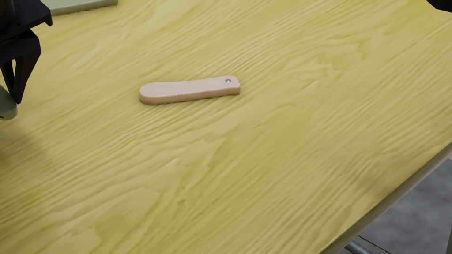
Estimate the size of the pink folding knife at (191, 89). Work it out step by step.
Physical span ≈ 10.1 cm
Edge pixels: (139, 94), (240, 85)
Span in pixels = √((240 − 139)² + (94 − 85)²) = 101 px
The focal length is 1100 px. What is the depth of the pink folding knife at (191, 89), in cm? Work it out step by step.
Distance from the camera = focal length × physical span / span in pixels = 1100 × 10.1 / 101 = 110.0 cm
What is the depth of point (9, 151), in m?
1.037
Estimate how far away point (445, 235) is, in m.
1.971
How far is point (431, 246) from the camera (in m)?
1.950
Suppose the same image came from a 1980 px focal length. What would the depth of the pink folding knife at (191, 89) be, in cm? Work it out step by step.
Distance from the camera = focal length × physical span / span in pixels = 1980 × 10.1 / 101 = 198.0 cm
